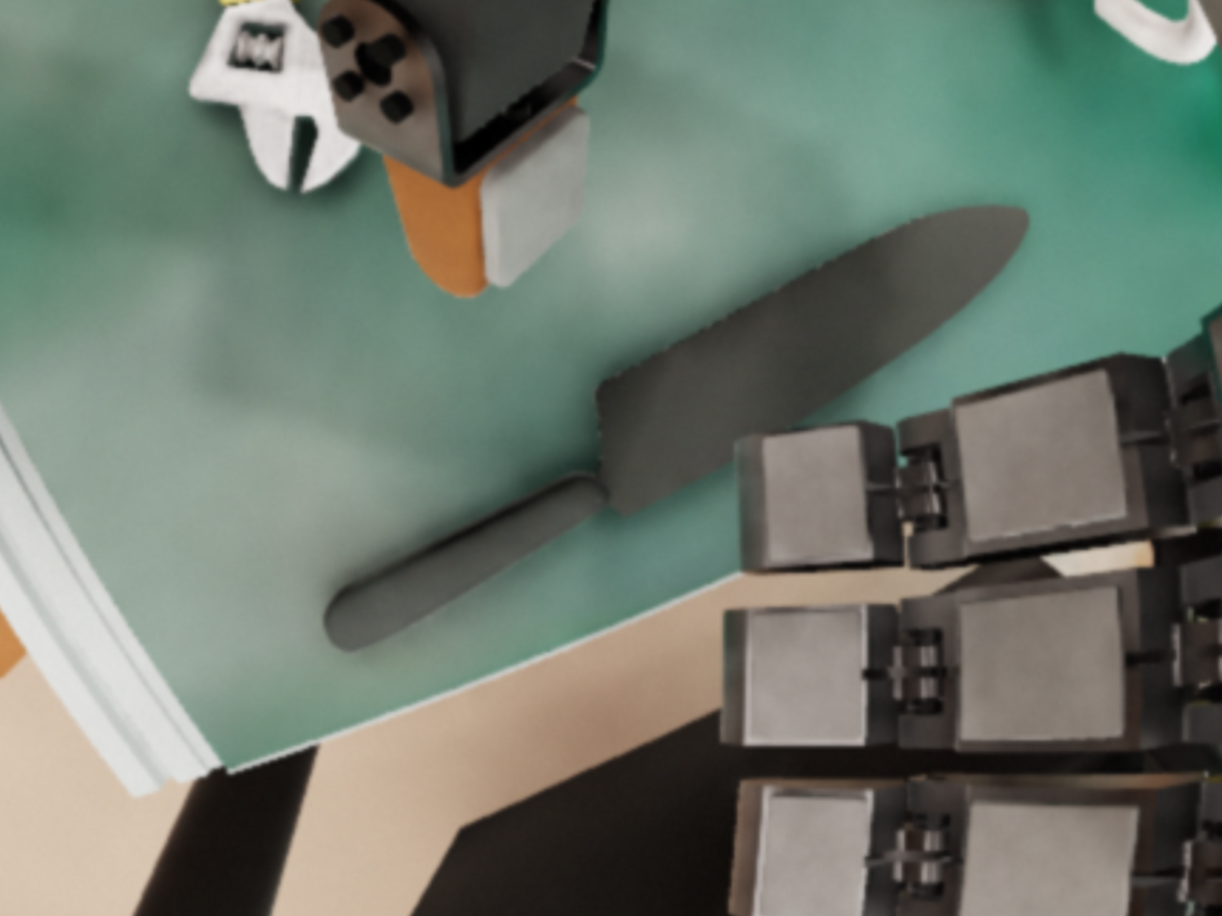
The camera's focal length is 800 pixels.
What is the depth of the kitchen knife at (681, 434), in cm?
23.6
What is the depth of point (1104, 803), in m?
0.100
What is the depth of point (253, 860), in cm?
54.4
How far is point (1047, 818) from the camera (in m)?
0.107
